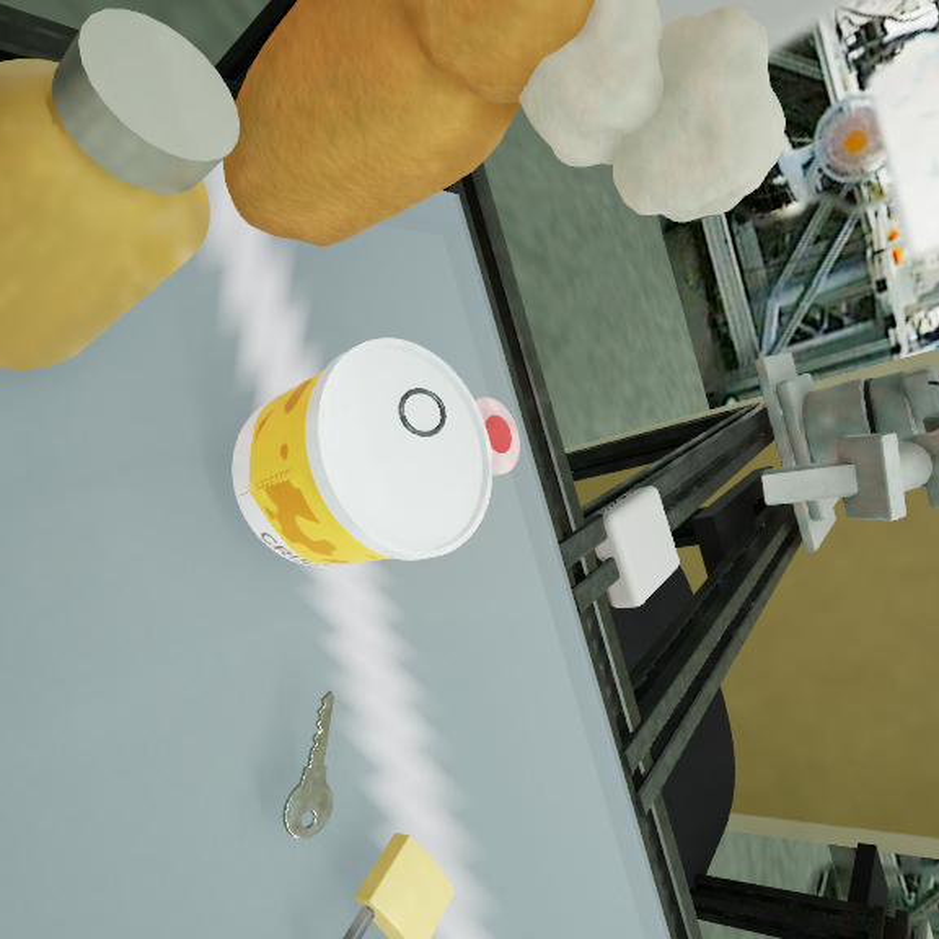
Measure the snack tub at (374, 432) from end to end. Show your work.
Real span ≈ 8.0 cm
Edges: (262, 539), (475, 401)
Apparent span = √((475 - 262)² + (539 - 401)²) = 254 px
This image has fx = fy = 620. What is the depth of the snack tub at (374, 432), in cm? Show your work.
Depth = focal length · real span / apparent span = 620 · 8.0 / 254 = 19.5 cm
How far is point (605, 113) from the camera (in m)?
0.162
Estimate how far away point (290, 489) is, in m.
0.173
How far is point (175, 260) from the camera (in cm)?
12.4
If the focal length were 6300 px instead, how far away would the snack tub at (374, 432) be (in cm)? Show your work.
Depth = focal length · real span / apparent span = 6300 · 8.0 / 254 = 198.4 cm
